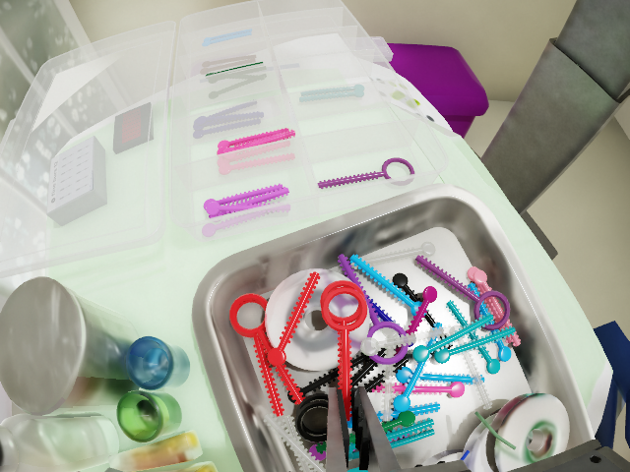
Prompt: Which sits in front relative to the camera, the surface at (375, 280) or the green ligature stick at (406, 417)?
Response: The green ligature stick at (406, 417) is in front.

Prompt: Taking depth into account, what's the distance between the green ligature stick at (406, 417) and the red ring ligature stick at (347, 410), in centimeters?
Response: Straight line: 3.9 centimeters.

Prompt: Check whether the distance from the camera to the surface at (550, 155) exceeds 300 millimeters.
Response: yes

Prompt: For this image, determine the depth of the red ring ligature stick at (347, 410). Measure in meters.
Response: Close to 0.160 meters.

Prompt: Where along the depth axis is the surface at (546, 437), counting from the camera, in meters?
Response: About 0.130 meters from the camera.

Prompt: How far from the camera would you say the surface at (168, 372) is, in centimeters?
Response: About 15.7 centimeters.

